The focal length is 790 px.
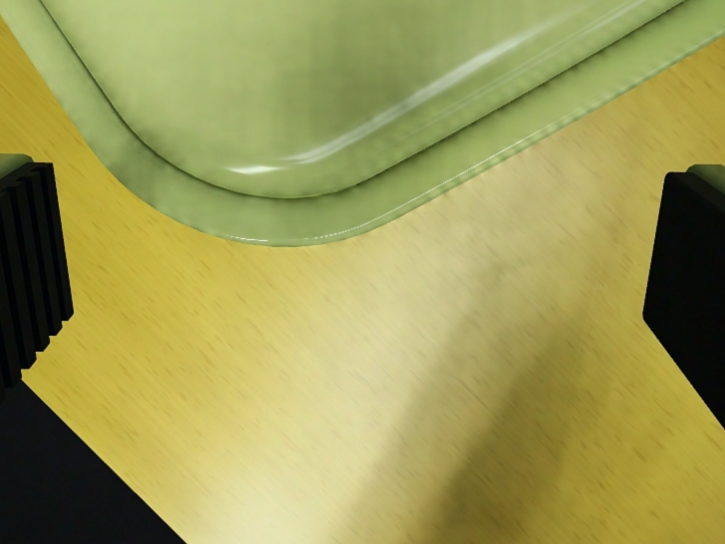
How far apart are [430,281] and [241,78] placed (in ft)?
1.004

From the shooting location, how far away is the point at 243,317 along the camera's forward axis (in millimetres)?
445

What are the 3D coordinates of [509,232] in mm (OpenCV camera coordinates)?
(79, -21, 426)

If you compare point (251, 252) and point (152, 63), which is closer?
point (152, 63)

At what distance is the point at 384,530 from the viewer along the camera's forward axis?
0.454 meters

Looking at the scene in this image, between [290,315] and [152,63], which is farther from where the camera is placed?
[290,315]

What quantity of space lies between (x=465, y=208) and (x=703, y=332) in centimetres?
34.4

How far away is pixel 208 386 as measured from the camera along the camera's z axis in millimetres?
452

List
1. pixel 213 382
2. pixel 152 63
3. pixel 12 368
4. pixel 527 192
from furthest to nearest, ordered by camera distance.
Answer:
pixel 213 382, pixel 527 192, pixel 152 63, pixel 12 368

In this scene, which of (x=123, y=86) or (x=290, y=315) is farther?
(x=290, y=315)

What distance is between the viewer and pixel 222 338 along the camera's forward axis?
0.447 metres

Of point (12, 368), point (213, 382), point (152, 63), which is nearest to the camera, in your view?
point (12, 368)

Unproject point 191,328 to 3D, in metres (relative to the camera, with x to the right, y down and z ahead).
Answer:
(-0.097, 0.032, 0.448)

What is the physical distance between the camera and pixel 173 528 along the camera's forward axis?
465mm

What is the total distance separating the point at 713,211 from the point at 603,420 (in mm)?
375

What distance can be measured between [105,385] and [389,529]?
7.24 inches

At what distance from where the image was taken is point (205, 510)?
1.515ft

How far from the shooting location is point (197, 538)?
0.464 metres

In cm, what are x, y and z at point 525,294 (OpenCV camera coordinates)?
(8.9, 1.2, 42.9)

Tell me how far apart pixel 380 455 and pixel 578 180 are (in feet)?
0.614

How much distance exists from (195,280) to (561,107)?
33.4 centimetres

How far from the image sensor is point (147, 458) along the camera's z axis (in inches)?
18.13

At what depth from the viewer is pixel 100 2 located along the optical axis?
0.135 meters
